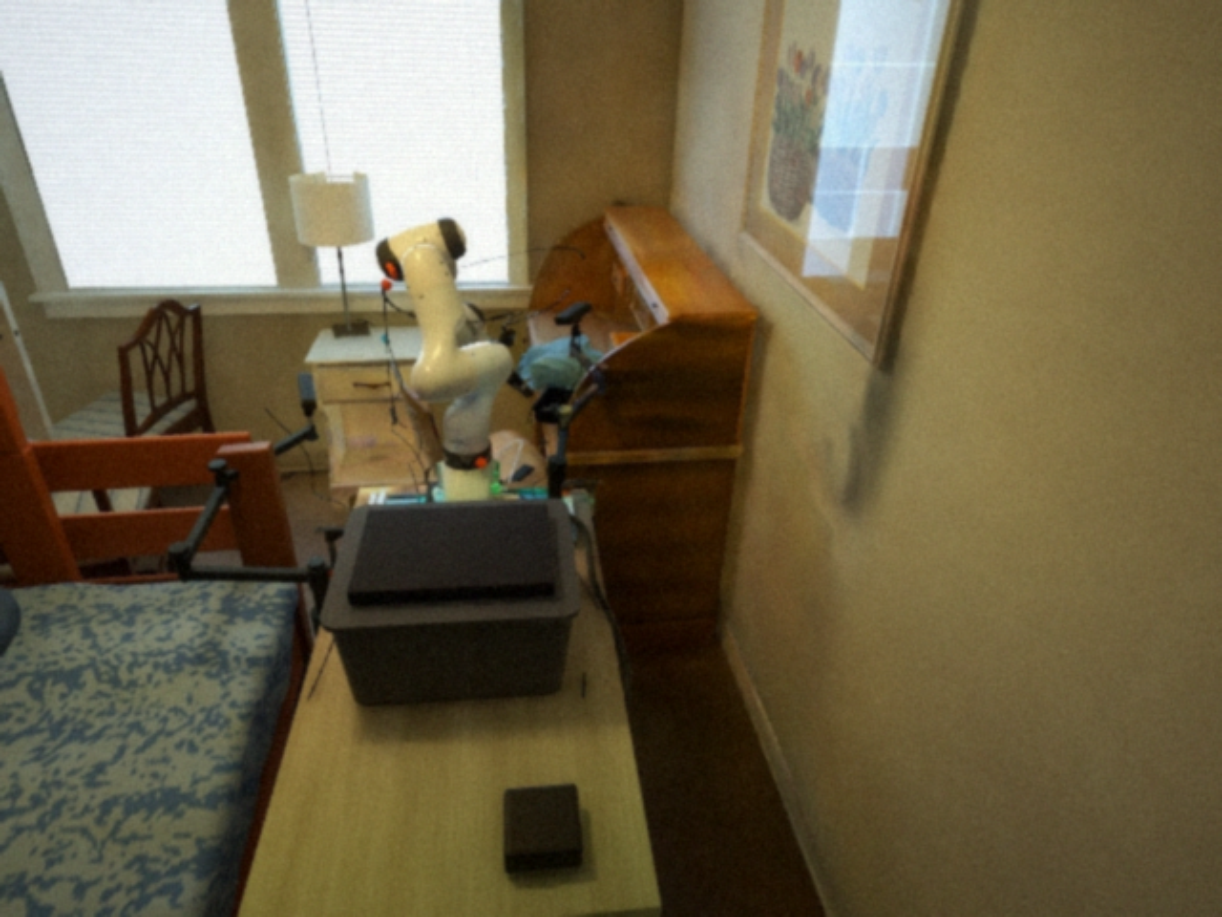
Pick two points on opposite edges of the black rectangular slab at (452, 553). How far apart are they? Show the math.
Actual span: about 35.8 cm
Edges: (355, 557), (551, 550)
Span in the image = sqrt((551 - 355)^2 + (557 - 550)^2) = 196 px
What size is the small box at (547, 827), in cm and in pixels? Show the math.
Actual span: about 11.9 cm
Edges: (504, 831), (582, 825)
Span in the image = sqrt((582 - 504)^2 + (831 - 825)^2) = 78 px
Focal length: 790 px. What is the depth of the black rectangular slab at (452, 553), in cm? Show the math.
Distance from the camera = focal length * actual span / span in the image = 790 * 35.8 / 196 = 144.3 cm
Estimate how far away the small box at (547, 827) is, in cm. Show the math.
Distance from the camera = focal length * actual span / span in the image = 790 * 11.9 / 78 = 120.5 cm
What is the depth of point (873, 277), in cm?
153.8
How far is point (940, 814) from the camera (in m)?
1.434
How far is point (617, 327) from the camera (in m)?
3.176
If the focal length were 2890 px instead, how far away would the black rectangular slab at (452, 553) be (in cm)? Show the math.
Distance from the camera = focal length * actual span / span in the image = 2890 * 35.8 / 196 = 527.9 cm
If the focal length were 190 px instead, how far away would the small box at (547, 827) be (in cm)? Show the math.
Distance from the camera = focal length * actual span / span in the image = 190 * 11.9 / 78 = 29.0 cm
